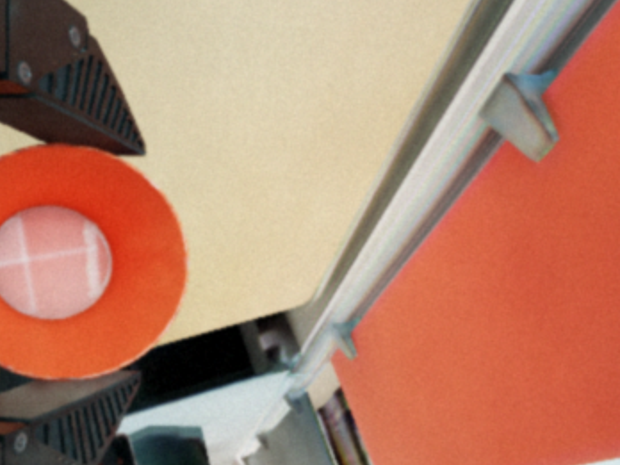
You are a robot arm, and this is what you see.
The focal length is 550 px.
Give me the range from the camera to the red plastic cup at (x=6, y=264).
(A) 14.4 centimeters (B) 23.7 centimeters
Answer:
B
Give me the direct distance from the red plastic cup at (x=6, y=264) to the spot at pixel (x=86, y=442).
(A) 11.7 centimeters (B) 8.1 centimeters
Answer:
A
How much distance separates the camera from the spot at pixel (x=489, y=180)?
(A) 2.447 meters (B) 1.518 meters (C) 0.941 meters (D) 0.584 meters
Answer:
D
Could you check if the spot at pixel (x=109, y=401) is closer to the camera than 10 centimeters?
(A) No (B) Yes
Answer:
A
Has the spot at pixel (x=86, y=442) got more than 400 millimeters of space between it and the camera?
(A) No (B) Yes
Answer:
A
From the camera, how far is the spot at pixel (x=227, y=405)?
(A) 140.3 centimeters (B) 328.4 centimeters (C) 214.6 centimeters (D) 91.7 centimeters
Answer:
A
